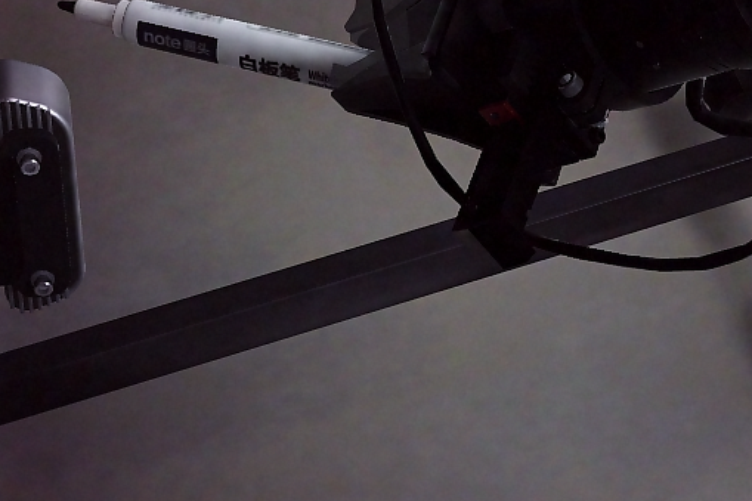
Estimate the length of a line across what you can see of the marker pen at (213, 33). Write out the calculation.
Real size ≈ 1.5 cm
Edges: (207, 62), (217, 16)
Size in pixels = √((217 - 207)² + (62 - 16)²) = 47 px
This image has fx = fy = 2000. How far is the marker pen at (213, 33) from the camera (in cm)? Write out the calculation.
Distance = focal length × real size / size in pixels = 2000 × 1.5 / 47 = 63.8 cm
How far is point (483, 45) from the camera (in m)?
0.579
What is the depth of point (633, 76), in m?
0.565
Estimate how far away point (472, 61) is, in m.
0.573
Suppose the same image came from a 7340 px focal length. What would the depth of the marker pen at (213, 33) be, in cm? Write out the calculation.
Distance = focal length × real size / size in pixels = 7340 × 1.5 / 47 = 234.3 cm
